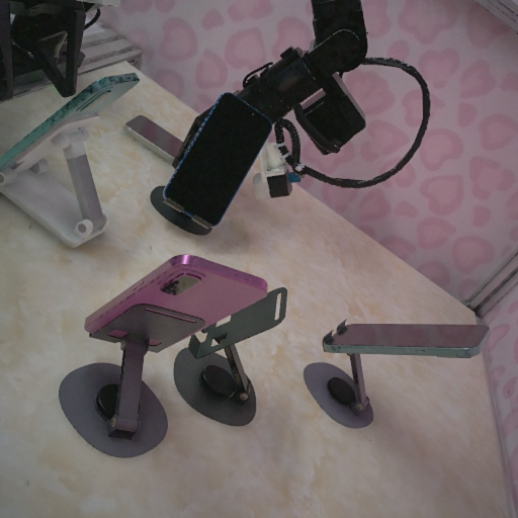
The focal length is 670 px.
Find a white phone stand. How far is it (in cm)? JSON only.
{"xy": [27, 175], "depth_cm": 65.5}
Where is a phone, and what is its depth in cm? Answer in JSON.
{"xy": [90, 96], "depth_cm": 55.9}
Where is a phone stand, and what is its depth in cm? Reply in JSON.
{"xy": [135, 413], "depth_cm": 48.7}
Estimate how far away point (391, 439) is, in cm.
68.6
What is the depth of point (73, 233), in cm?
62.5
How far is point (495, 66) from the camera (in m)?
1.050
